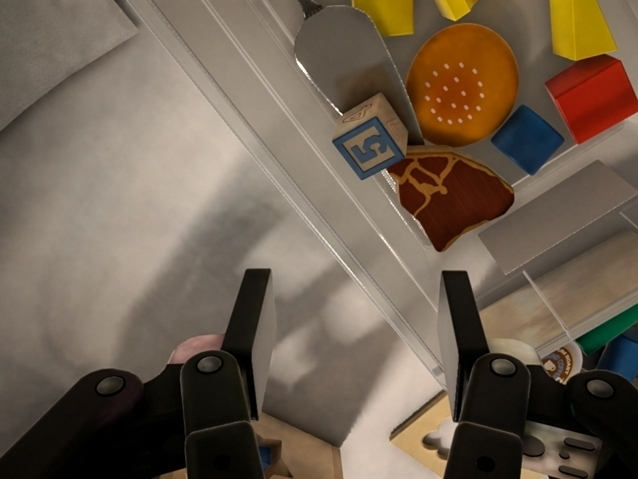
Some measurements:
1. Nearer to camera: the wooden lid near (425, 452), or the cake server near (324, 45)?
cake server
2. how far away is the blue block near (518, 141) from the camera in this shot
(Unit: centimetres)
33.1
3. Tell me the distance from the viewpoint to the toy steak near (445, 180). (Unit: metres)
0.345
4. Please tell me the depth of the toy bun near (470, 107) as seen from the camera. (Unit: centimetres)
33.1
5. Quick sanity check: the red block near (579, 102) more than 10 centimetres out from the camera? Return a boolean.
True
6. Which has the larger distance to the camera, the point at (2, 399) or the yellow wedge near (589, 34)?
point at (2, 399)
